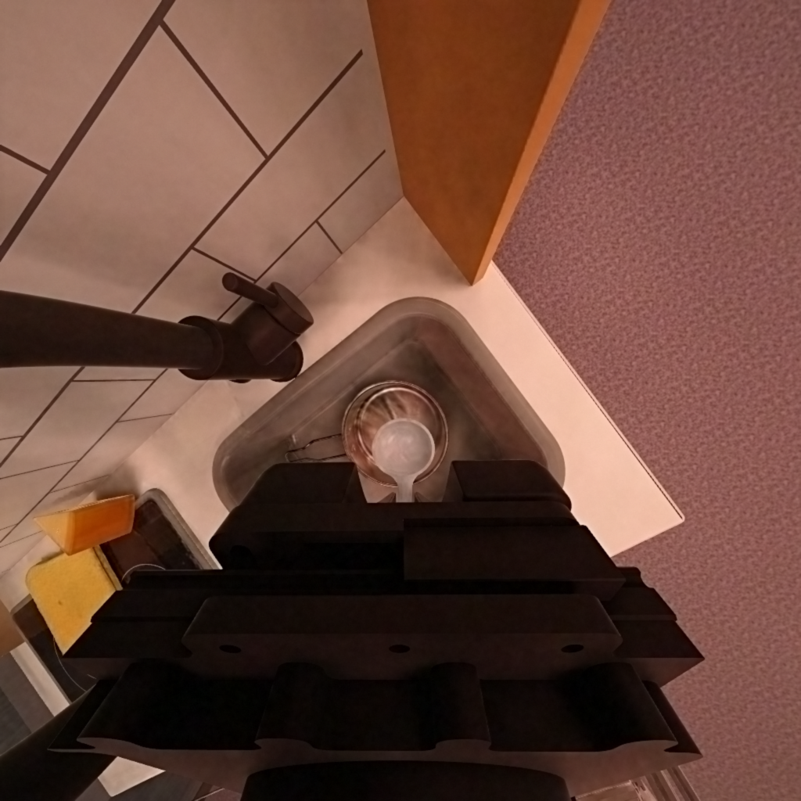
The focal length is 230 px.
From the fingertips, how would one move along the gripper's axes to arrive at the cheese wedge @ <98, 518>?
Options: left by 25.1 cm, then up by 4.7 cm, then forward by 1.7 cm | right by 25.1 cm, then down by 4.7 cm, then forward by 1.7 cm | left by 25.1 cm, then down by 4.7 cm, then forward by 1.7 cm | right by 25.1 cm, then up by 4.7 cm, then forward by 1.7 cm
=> left by 25.1 cm, then down by 4.7 cm, then forward by 1.7 cm
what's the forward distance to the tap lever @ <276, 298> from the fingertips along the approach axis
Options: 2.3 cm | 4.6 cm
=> 2.3 cm
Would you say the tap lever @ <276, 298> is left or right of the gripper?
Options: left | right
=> left
